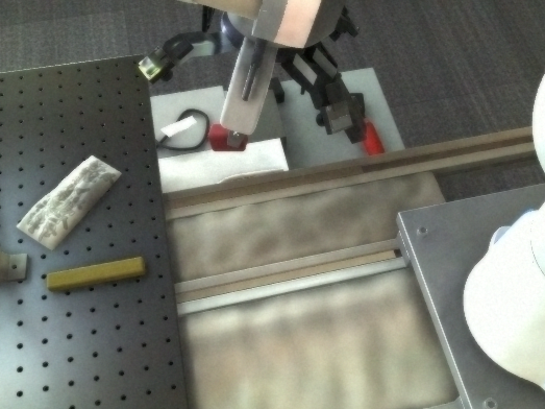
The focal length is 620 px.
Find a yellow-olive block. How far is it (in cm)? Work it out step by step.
Pixel: (117, 267)
Edge pixels: (46, 283), (144, 265)
Apparent size = √((144 - 46)² + (283 - 265)²) = 100 px
Physical size ≈ 10.6 cm
Distance = focal length · physical size / apparent size = 620 · 10.6 / 100 = 65.7 cm
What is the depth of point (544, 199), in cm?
73.8
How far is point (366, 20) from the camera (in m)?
2.060
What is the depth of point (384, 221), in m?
0.764
